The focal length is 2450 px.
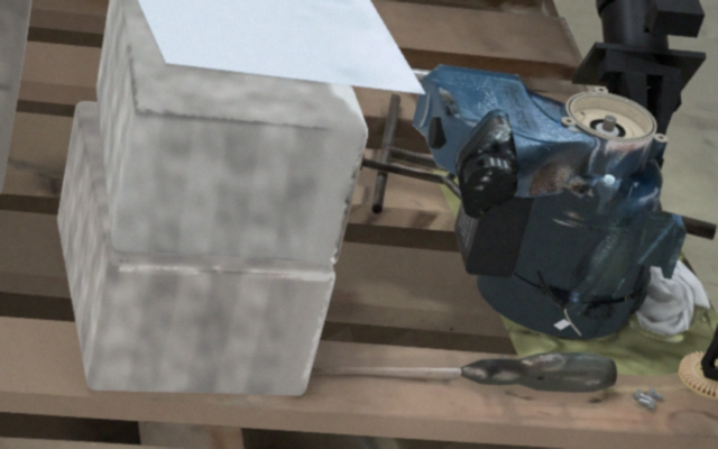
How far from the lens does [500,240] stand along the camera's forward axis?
2.03 m

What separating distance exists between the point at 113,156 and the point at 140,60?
0.283ft

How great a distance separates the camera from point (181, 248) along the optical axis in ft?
5.98

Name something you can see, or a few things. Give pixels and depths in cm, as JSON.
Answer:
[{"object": "grey-white box", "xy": [196, 146], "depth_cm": 177.3}, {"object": "dark handled screwdriver", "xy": [592, 378], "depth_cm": 198.3}, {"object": "blue water pump", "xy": [565, 222], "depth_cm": 200.8}]

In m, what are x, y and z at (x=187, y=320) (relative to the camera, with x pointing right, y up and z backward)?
(-0.129, -0.072, -1.849)

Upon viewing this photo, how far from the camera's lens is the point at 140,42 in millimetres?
1825

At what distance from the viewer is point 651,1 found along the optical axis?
2081mm

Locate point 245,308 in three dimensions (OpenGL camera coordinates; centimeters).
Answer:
(-8.6, -6.3, -185.4)

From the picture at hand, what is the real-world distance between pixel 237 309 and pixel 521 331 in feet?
1.02

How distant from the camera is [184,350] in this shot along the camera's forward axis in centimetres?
186.5

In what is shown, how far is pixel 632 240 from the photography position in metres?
2.02

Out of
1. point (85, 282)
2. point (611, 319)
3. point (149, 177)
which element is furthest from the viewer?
point (611, 319)

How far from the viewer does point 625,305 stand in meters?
2.06

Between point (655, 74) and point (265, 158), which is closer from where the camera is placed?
point (265, 158)

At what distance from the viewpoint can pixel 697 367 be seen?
203.3 centimetres

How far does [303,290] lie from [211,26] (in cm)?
21.2

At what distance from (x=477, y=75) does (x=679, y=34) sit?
0.604 feet

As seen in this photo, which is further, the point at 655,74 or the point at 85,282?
the point at 655,74
